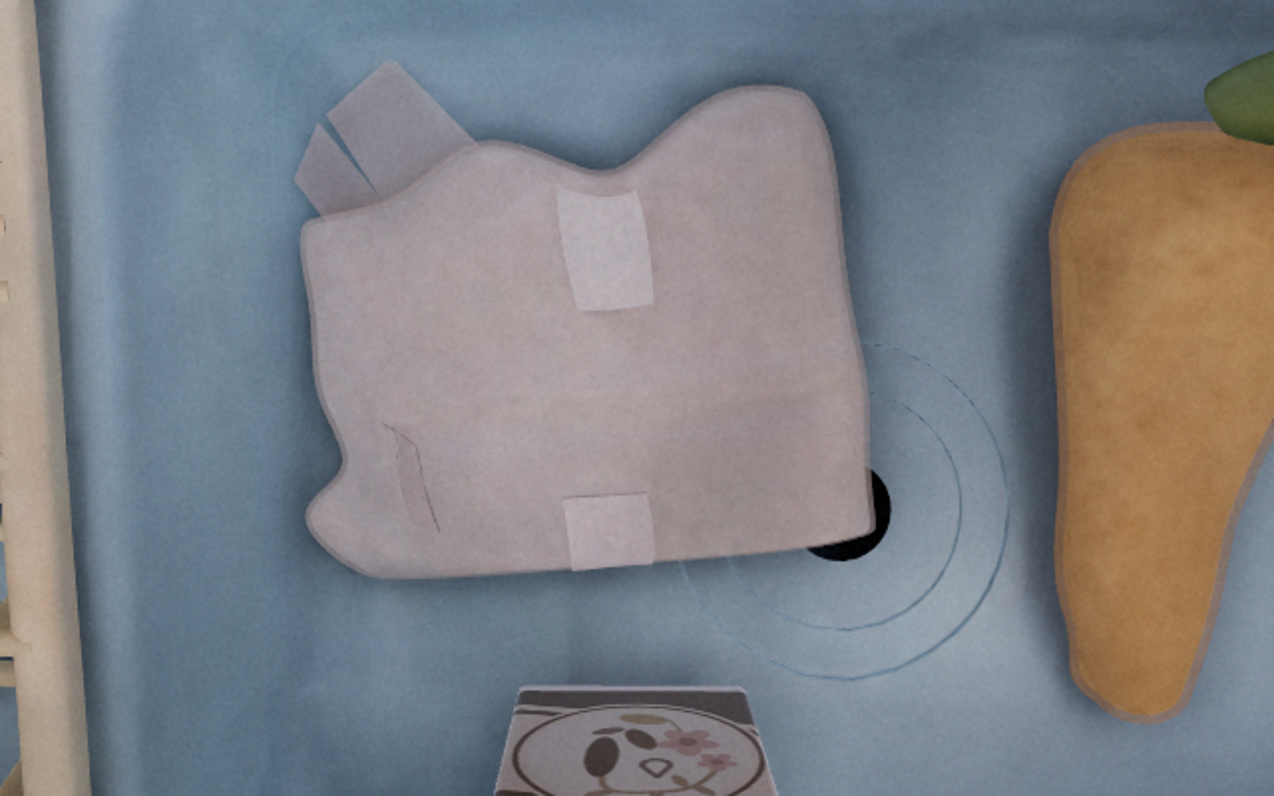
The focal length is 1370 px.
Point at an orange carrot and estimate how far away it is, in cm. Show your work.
Location: (1147, 462)
Edges: (1161, 123), (1161, 722)
Span in pixels = 722 − 123 = 599 px
Actual span ≈ 9.9 cm
Distance from the camera = focal length × actual span / span in pixels = 1370 × 9.9 / 599 = 22.6 cm
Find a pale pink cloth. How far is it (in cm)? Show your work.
Location: (645, 422)
Edges: (310, 322), (851, 306)
Span in pixels = √((851 − 310)² + (322 − 306)²) = 541 px
Actual span ≈ 9.0 cm
Distance from the camera = focal length × actual span / span in pixels = 1370 × 9.0 / 541 = 22.8 cm
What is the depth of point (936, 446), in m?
0.24
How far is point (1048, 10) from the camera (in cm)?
22.6
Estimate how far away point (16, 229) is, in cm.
17.5
